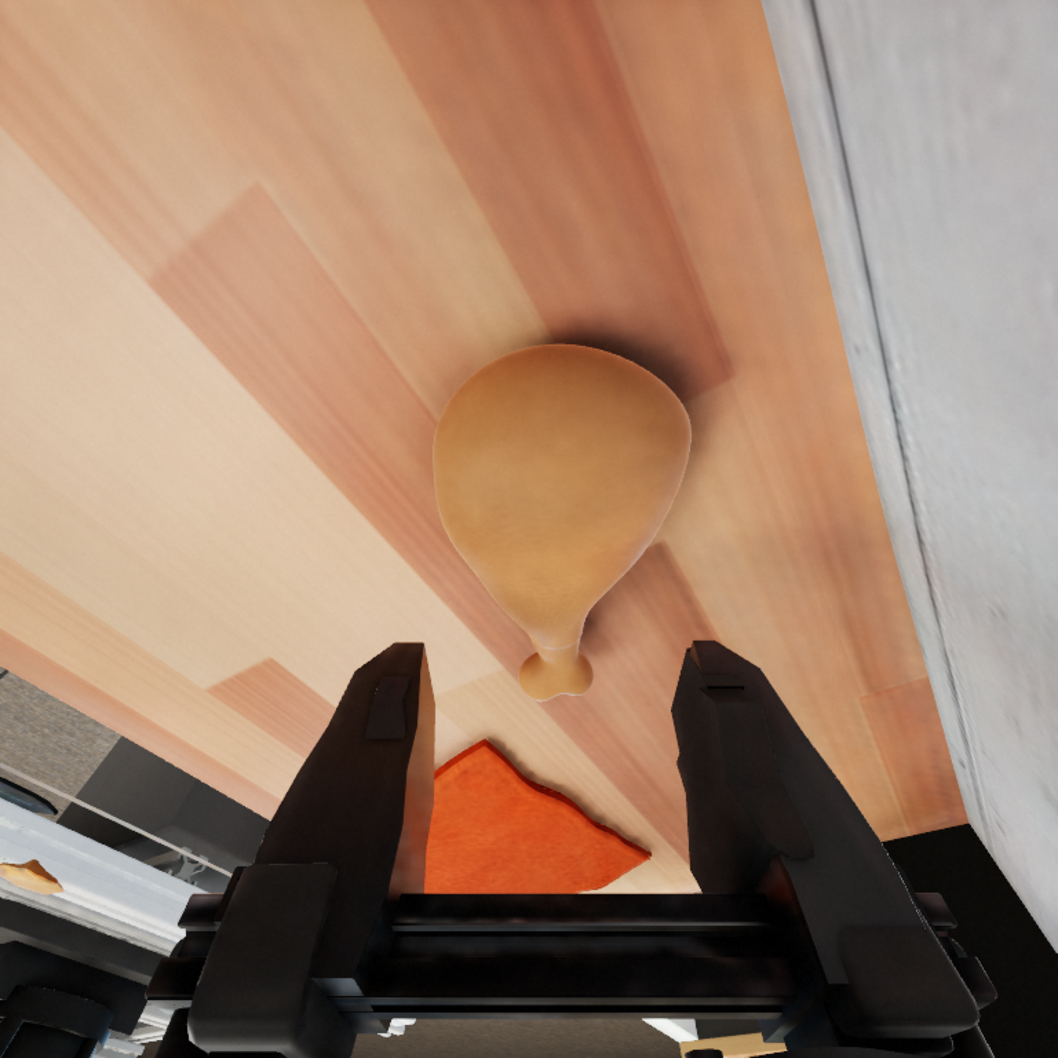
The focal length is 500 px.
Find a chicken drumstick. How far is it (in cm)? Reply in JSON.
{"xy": [533, 486], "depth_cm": 8.3}
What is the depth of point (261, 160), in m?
0.084
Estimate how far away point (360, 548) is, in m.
0.129
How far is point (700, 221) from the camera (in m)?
0.088
